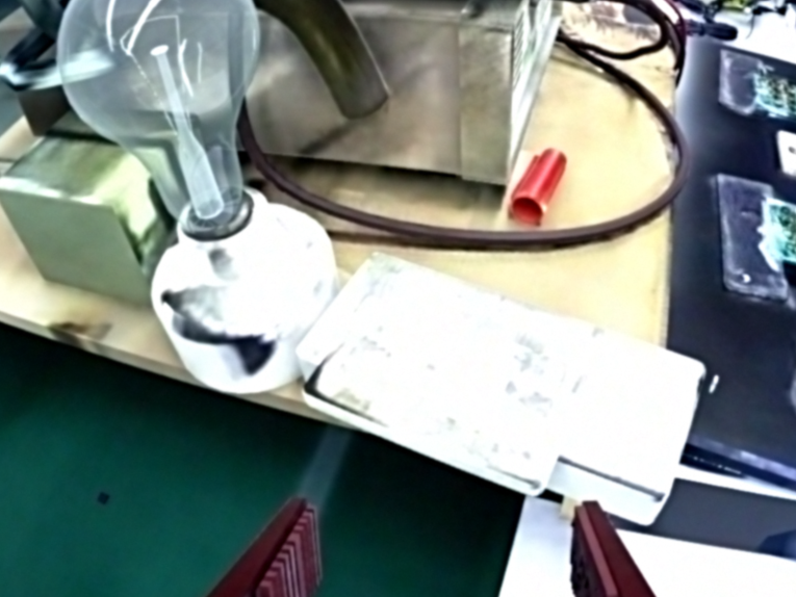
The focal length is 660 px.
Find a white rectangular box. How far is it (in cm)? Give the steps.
Pixel: (592, 393)
Edges: (314, 325), (682, 451)
Span in pixels = sqrt((682 - 314)^2 + (451 - 325)^2) = 389 px
True span: about 15.1 cm
Depth = focal length * true span / span in pixels = 660 * 15.1 / 389 = 25.6 cm
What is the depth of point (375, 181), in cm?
36.5
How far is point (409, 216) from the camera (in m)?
0.34
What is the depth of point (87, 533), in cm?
30.7
